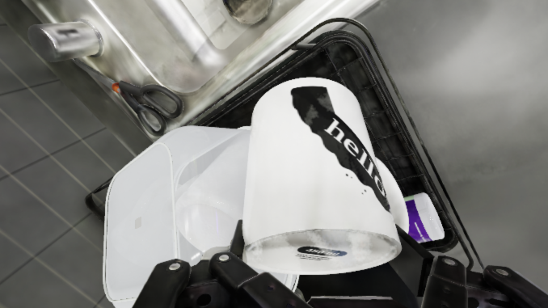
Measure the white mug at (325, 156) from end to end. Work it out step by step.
Real span ≈ 12.8 cm
Edge pixels: (325, 78), (325, 274)
Span in the image = 274 - 78 = 196 px
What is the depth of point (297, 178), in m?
0.117
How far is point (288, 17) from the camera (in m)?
0.256
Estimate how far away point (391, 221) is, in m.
0.118
